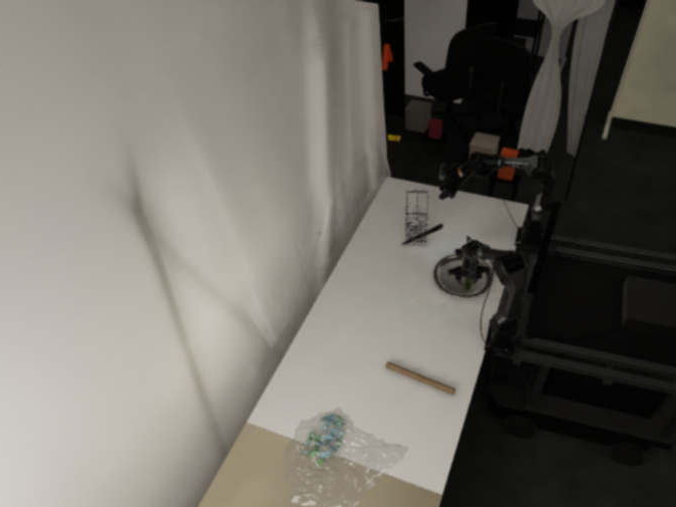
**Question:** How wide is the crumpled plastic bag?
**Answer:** 0.33 m

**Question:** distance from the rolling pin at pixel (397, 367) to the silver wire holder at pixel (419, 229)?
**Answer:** 0.79 m

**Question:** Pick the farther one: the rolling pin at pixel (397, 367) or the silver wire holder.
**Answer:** The silver wire holder

